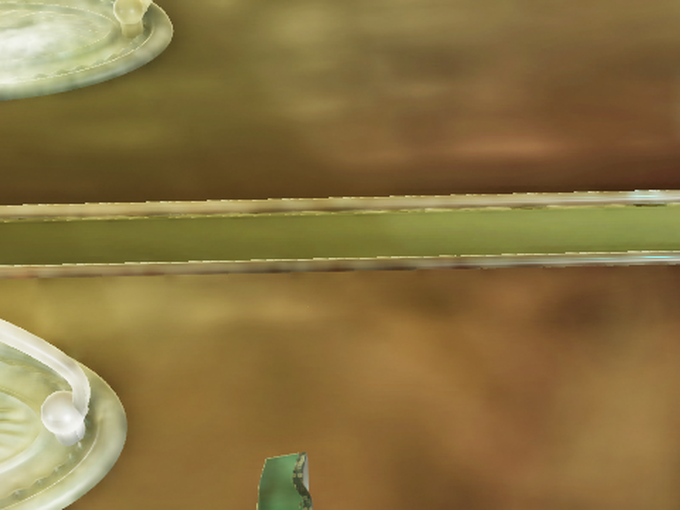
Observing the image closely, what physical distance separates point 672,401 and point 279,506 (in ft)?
0.33

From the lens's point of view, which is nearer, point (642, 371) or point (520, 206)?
point (642, 371)

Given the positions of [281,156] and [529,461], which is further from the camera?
[281,156]

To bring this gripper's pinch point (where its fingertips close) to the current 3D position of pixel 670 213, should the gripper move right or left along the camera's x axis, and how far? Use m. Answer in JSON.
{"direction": "right", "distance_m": 0.051}

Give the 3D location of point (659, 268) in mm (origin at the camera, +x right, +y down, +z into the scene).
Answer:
(71, 3, 230)

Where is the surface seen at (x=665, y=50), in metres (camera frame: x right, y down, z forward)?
(0.088, -0.055, 0.279)

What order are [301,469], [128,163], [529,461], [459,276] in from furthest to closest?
[128,163], [459,276], [529,461], [301,469]

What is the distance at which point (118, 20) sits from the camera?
0.942ft

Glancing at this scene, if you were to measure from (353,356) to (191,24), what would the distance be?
121 mm

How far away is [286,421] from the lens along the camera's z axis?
20.5cm

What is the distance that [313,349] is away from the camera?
0.22 m

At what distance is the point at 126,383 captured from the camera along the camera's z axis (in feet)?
0.69

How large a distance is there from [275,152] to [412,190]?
0.04 m

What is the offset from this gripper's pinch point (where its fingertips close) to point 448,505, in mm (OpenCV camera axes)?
(-5, 8, 22)

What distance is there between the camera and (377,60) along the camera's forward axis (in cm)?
27.7

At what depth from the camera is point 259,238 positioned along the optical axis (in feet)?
0.77

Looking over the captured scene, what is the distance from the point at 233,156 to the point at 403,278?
5.6 centimetres

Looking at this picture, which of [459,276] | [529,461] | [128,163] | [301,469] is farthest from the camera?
[128,163]

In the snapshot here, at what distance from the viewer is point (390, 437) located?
202mm

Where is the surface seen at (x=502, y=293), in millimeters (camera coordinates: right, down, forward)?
(36, 9, 225)

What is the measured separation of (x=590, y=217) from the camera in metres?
0.24

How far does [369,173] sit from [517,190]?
36 millimetres

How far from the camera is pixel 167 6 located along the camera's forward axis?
0.29m

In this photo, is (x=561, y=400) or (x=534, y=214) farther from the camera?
(x=534, y=214)

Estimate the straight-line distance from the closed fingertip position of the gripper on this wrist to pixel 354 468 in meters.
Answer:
0.04

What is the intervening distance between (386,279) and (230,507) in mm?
63
